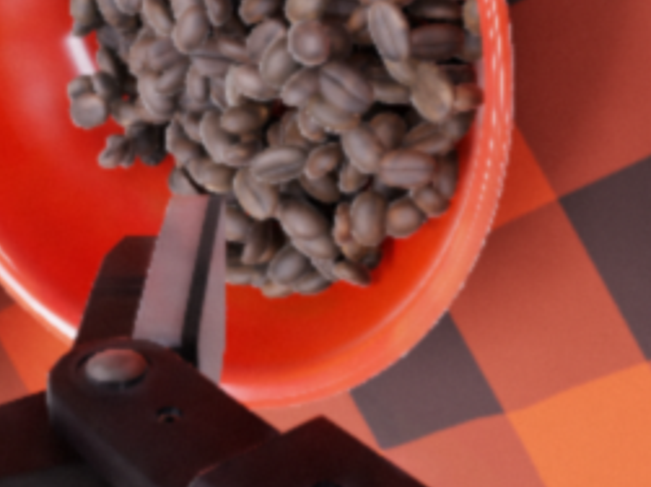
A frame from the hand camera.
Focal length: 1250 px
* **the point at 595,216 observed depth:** 26.8 cm
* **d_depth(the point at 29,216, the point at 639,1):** 5.5 cm
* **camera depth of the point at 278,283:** 27.6 cm
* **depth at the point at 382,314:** 24.8 cm
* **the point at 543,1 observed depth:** 25.5 cm
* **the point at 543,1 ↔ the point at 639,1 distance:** 2.0 cm
